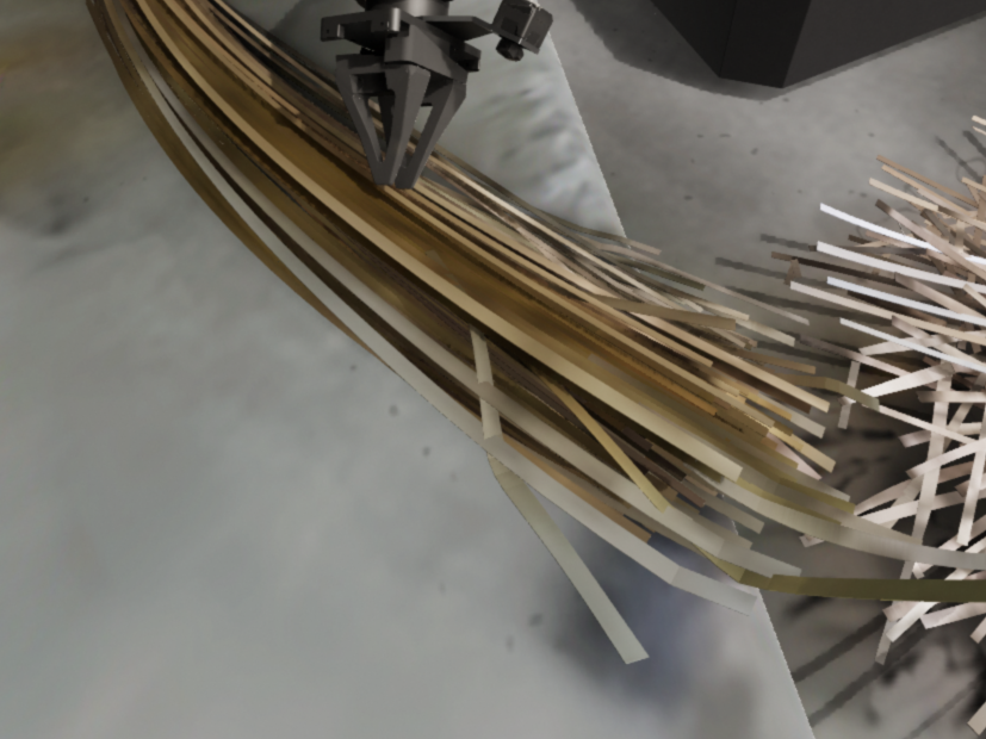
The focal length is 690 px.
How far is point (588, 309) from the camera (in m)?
0.455
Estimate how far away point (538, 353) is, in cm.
37.6
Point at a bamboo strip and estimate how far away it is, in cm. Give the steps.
Position in the image: (557, 298)
Edges: (382, 190), (772, 427)
Size in the image = √((772 - 382)² + (427 - 190)²) = 456 px
Real size ≈ 28.8 cm
Depth = focal length · real size / size in the image = 690 · 28.8 / 456 = 43.6 cm
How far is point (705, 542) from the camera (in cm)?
33.0
